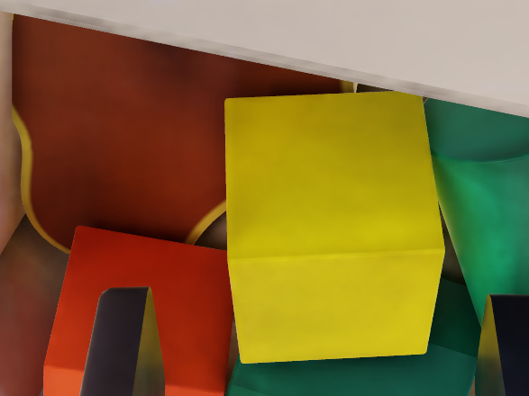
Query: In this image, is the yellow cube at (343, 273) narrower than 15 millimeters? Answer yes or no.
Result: no
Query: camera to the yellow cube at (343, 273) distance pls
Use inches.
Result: 5.6
